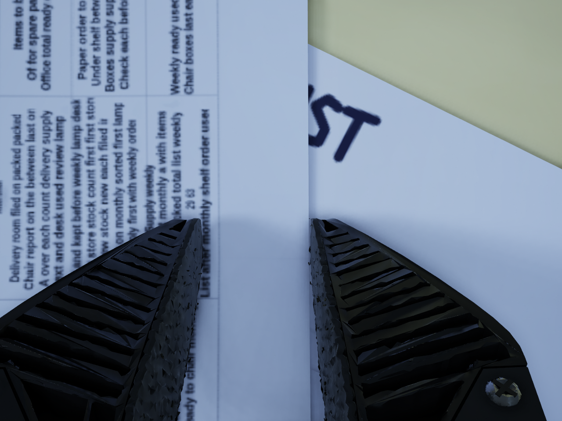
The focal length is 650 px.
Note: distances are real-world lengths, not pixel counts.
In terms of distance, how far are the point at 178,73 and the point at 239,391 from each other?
0.069 m

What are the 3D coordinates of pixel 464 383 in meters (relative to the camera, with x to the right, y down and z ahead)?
(0.025, 0.024, 0.089)

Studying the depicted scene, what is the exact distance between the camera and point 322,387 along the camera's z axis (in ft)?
0.382

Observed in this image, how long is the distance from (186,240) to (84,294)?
0.023m

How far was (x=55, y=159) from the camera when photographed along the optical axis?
0.460 feet

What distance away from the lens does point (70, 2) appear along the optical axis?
141 mm

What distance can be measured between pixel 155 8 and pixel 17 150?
43mm

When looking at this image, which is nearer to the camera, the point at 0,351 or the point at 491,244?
the point at 0,351

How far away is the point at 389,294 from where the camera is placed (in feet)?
0.349

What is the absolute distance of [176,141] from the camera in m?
0.141

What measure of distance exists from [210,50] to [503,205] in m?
0.072

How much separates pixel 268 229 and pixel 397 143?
3.4cm

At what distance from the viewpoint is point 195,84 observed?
14.0cm

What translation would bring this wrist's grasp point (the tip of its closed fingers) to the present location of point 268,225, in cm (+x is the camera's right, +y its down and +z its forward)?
(0.3, -0.1, 0.2)

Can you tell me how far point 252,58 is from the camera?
140mm

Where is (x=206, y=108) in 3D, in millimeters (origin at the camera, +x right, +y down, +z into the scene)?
(-16, -22, 140)

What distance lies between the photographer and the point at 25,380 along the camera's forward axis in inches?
3.51

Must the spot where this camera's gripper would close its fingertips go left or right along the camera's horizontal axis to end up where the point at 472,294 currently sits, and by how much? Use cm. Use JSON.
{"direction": "right", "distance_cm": 4.7}

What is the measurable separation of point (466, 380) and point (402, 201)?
58 millimetres

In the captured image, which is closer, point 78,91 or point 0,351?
point 0,351

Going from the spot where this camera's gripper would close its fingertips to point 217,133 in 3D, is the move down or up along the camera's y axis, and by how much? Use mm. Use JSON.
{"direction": "up", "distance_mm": 21}

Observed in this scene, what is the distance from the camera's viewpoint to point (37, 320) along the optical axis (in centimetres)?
10.1

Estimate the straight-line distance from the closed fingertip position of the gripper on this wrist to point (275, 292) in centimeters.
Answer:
1.4

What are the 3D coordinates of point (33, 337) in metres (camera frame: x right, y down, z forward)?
(-0.037, 0.019, 0.097)

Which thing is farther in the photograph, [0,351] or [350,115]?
[350,115]
